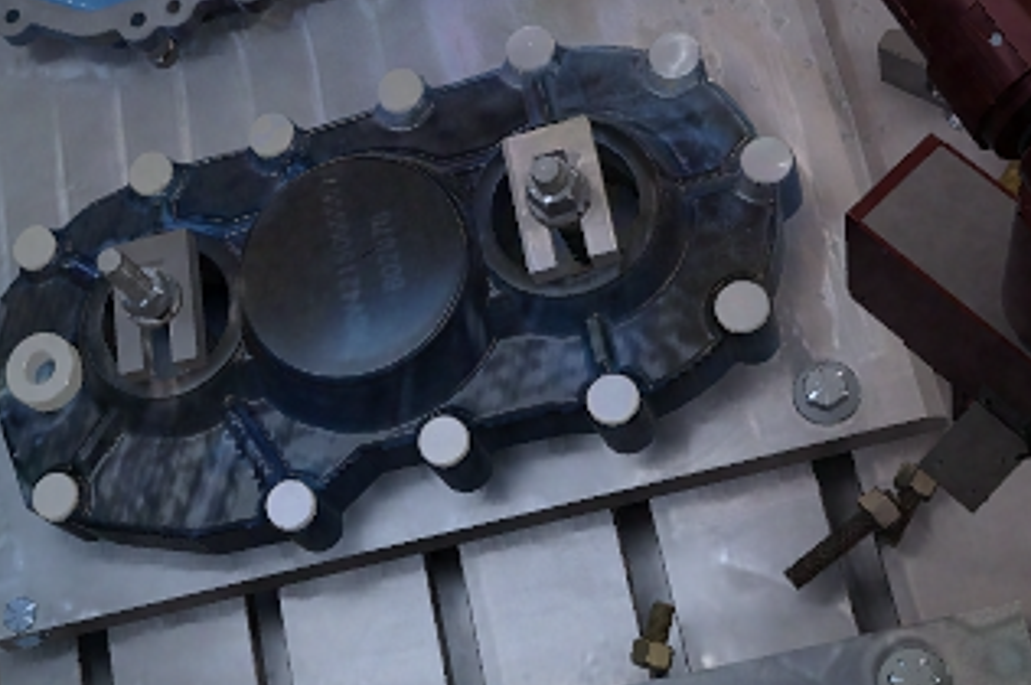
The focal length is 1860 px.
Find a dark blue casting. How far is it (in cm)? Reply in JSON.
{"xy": [376, 220], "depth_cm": 92.4}
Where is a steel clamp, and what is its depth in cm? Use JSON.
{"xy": [575, 135], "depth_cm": 89.6}
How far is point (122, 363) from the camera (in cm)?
94.6
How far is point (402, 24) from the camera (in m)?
1.040
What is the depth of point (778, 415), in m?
0.896
